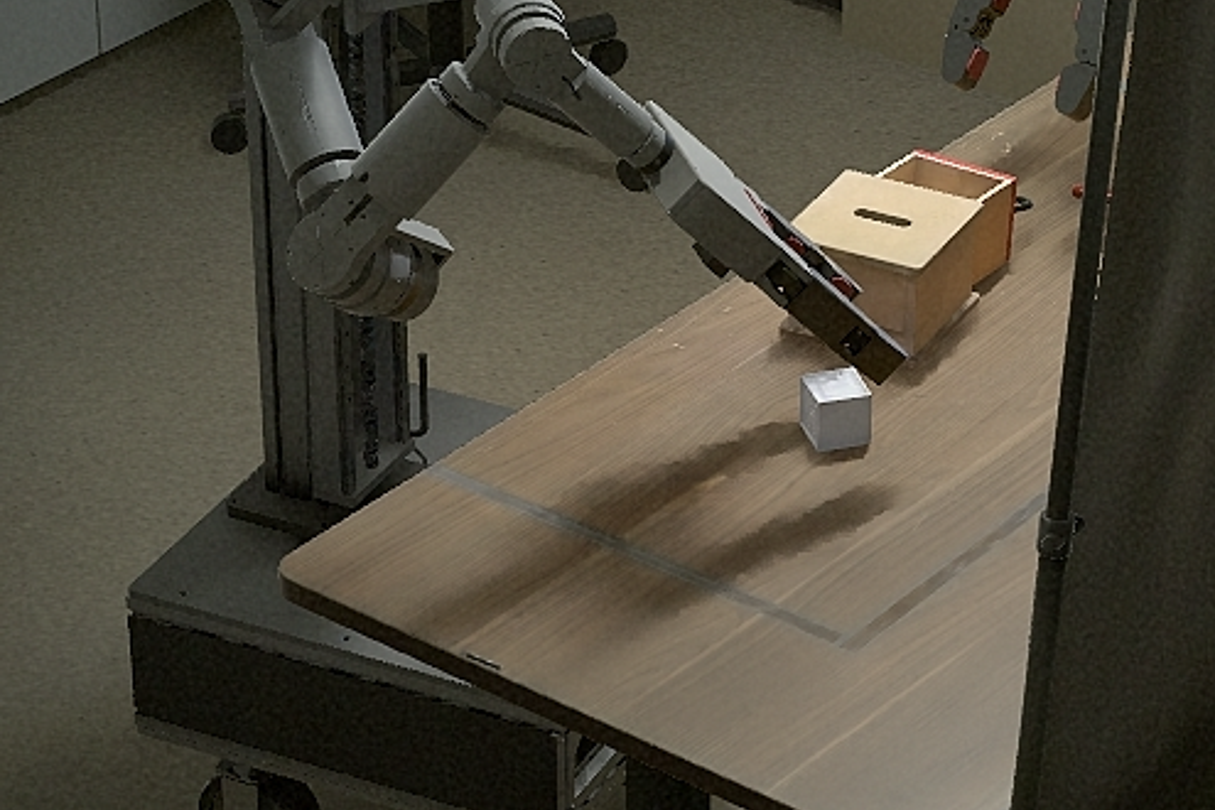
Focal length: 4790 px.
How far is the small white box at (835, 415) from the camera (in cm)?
454.4
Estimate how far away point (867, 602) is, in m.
4.235
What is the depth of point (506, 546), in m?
4.307
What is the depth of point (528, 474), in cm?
441.2
